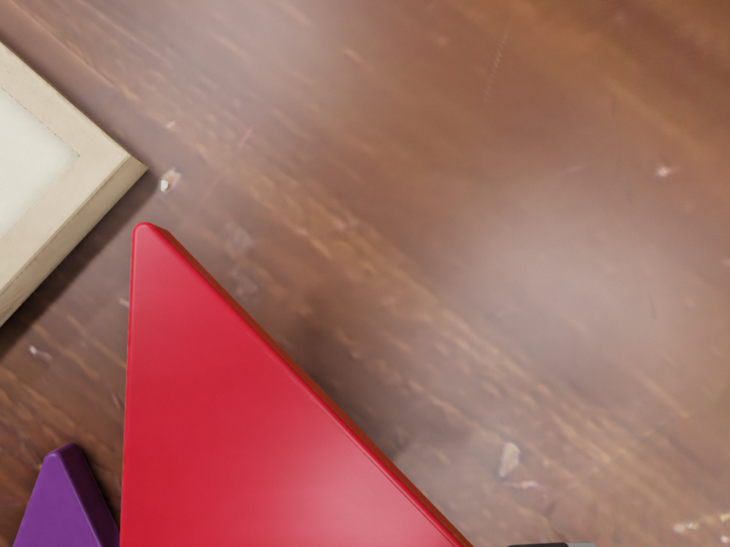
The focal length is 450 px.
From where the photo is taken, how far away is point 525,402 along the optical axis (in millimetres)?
131

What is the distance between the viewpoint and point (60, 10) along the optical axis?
5.28 inches

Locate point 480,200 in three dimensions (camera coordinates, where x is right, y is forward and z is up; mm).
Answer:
(35, 135, 22)

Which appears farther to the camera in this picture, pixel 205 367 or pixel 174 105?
pixel 174 105

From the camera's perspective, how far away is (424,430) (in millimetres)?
129

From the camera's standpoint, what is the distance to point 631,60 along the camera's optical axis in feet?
0.458

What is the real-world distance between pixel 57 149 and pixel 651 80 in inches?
7.05

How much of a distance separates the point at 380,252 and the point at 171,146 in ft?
0.228

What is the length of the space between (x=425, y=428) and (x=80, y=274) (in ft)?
0.358

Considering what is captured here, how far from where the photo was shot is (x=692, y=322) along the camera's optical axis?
5.28 inches

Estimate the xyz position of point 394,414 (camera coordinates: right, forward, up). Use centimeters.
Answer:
(0.9, 12.9, -4.1)

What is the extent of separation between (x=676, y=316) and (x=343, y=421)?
0.113 meters

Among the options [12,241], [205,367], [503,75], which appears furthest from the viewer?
[503,75]

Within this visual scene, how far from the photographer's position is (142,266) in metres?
0.076

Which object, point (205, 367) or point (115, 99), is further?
point (115, 99)

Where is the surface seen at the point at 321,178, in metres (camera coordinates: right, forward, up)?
(-0.013, 0.133, 0.028)

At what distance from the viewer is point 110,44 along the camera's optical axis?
0.134m

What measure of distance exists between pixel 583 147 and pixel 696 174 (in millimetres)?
36

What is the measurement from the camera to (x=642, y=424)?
131 millimetres

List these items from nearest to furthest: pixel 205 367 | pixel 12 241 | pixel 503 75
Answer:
pixel 205 367
pixel 12 241
pixel 503 75

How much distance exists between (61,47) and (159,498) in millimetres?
133

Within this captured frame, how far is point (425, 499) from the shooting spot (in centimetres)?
8.2

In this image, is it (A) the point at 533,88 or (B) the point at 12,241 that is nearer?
(B) the point at 12,241
